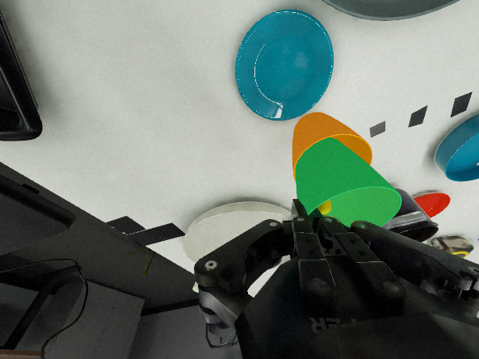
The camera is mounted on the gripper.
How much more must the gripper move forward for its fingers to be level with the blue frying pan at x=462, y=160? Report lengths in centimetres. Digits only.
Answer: 15.3
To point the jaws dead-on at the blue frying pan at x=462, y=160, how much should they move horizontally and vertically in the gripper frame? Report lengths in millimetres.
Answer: 273 to the right / 16 up
